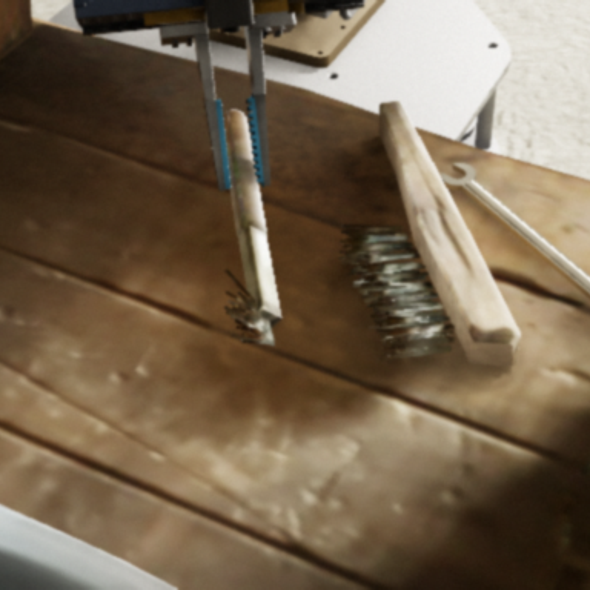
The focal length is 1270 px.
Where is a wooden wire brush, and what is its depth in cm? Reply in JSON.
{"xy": [430, 203], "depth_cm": 73.0}
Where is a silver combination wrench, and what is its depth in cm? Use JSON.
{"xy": [572, 271], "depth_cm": 70.7}
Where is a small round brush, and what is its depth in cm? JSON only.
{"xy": [268, 303], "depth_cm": 62.9}
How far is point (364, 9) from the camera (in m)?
1.505
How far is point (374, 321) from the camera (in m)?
0.680
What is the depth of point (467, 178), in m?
0.775
